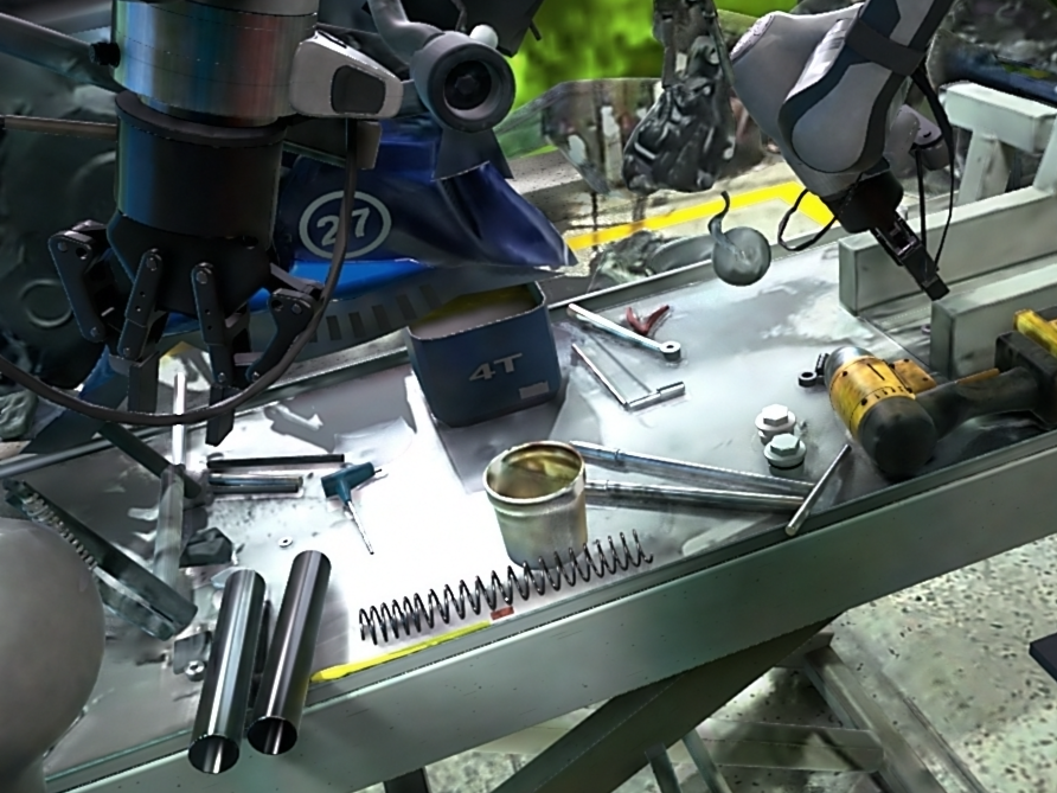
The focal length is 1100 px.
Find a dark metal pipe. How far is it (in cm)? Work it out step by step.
Location: (234, 654)
Opposite edges: (206, 667), (252, 676)
Span in the image = sqrt((252 - 206)**2 + (676 - 667)**2) = 47 px
Real span ~ 3.6 cm
Distance = focal length * real span / span in the image = 1100 * 3.6 / 47 = 84.3 cm
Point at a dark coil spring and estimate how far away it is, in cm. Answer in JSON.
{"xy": [525, 568], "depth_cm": 94.3}
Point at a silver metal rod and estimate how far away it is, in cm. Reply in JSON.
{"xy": [766, 480], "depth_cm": 104.7}
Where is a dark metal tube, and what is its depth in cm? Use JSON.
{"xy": [296, 652], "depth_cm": 87.2}
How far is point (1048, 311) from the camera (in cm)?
111.8
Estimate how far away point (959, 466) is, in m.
1.013
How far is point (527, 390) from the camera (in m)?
1.219
